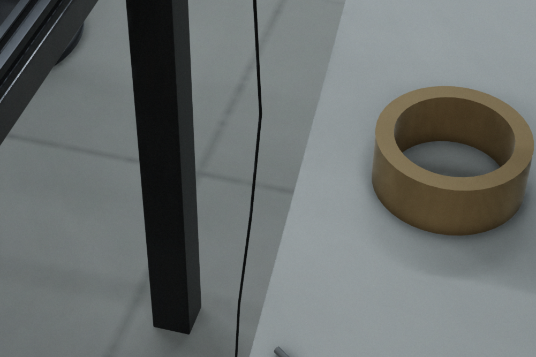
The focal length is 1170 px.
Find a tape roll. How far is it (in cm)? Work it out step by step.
Position in the image: (409, 189)
Opposite edges: (373, 149), (529, 171)
Size in pixels = sqrt((529 - 373)^2 + (171 - 149)^2) = 158 px
Actual size ≈ 9.1 cm
Depth = focal length * actual size / size in pixels = 1170 * 9.1 / 158 = 67.4 cm
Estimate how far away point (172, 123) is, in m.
1.28
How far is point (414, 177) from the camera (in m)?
0.66
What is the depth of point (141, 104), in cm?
127.8
